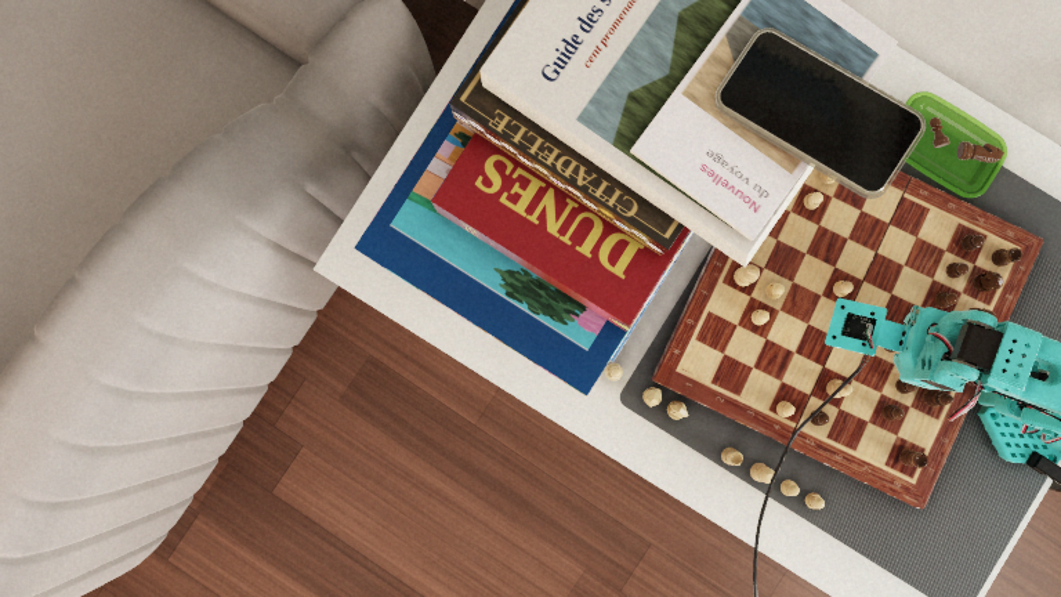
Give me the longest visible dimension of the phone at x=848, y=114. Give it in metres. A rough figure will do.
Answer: Approx. 0.14 meters
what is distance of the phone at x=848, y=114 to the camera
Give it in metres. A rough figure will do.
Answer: Approx. 0.79 meters
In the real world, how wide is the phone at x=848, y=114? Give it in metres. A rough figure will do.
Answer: Approx. 0.07 meters
